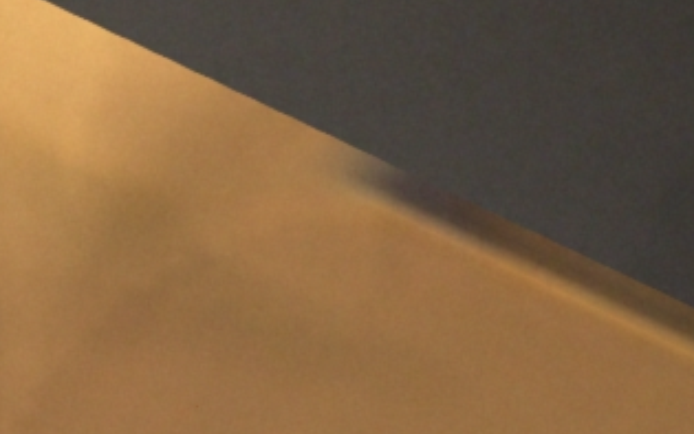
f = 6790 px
The spot at column 510, row 289 appears at a camera distance of 57.2 centimeters.
The spot at column 369, row 285 appears at a camera distance of 57.1 centimeters.
The spot at column 488, row 84 appears at a camera distance of 116.2 centimeters.
The spot at column 305, row 267 appears at a camera distance of 57.1 centimeters.
The spot at column 461, row 247 appears at a camera distance of 57.3 centimeters.
The spot at column 388, row 170 appears at a camera distance of 57.5 centimeters.
The spot at column 14, row 38 lies at roughly 57.6 centimeters from the camera.
